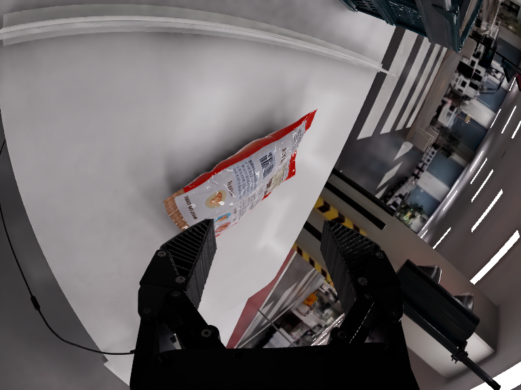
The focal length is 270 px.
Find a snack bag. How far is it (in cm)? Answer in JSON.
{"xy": [193, 206], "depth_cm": 27.8}
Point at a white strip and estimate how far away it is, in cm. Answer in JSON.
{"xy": [23, 22], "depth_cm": 9.0}
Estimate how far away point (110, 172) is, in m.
0.216
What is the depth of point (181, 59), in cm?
19.9
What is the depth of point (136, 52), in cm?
16.7
